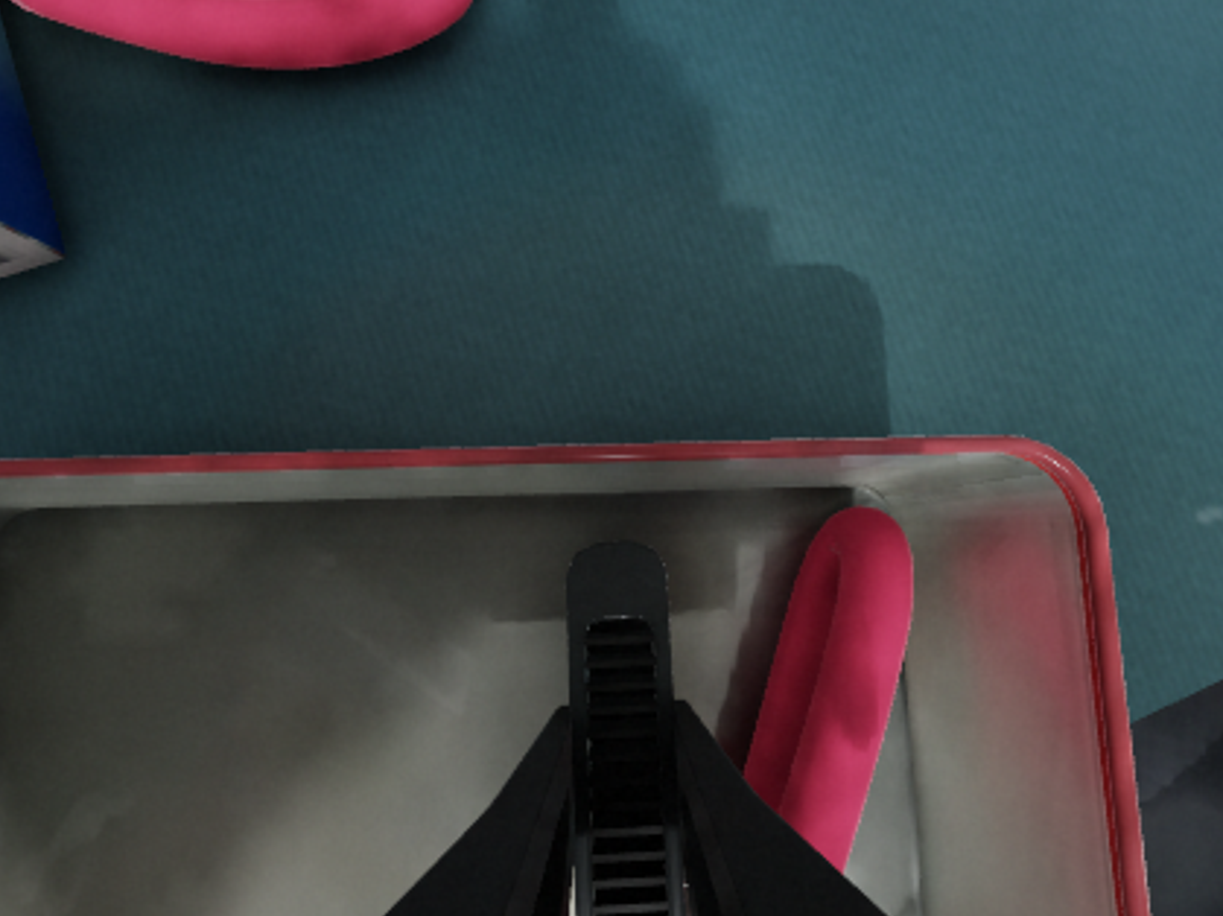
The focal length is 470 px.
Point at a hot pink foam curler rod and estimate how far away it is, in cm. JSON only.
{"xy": [389, 16], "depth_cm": 13.1}
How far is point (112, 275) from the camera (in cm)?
13.6
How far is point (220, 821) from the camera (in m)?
0.123
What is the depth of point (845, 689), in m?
0.096
